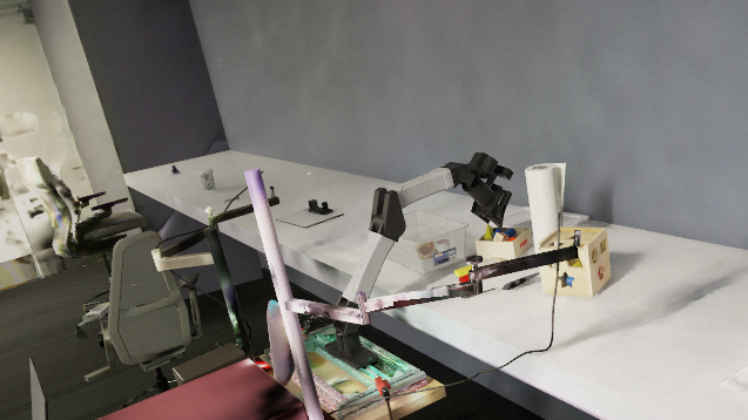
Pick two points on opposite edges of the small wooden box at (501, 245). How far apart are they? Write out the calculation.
True size ≈ 18.1 cm
Endpoints: (476, 251), (531, 239)
Size in the image = √((531 - 476)² + (251 - 239)²) = 56 px
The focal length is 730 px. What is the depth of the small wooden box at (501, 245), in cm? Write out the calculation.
Depth = focal length · true size / size in the image = 730 · 18.1 / 56 = 235.9 cm
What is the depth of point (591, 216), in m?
2.447
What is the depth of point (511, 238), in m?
2.251
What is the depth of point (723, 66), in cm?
185.2
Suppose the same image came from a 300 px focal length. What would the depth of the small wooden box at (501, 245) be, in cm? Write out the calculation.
Depth = focal length · true size / size in the image = 300 · 18.1 / 56 = 97.0 cm
